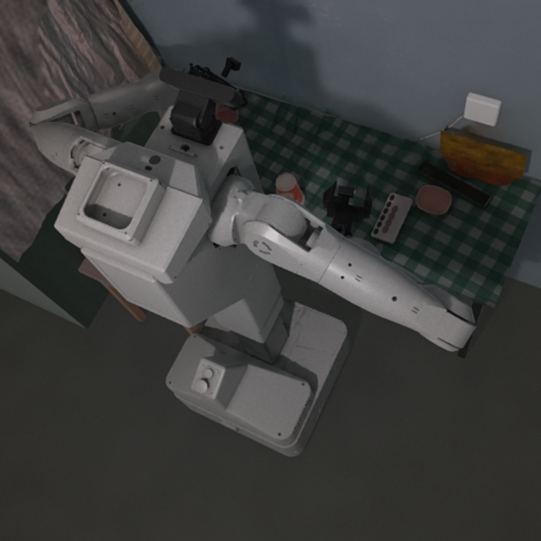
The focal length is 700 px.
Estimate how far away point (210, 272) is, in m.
1.575
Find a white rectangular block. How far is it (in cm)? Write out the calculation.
Position in the image: (395, 207)
Edges: (381, 212), (402, 223)
Size in the image = sqrt((402 - 381)^2 + (223 - 212)^2) = 24 px
Real size: about 7.2 cm
Distance = focal length * real size / size in the image = 700 * 7.2 / 24 = 210.0 cm
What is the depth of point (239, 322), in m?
2.073
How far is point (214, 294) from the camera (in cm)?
164.3
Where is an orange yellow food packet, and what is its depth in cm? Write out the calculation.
Position in the image: (482, 157)
Edges: (439, 149), (523, 173)
Size in the image = sqrt((523 - 439)^2 + (173 - 149)^2) = 87 px
Real size: about 24.8 cm
Distance = focal length * real size / size in the image = 700 * 24.8 / 87 = 199.5 cm
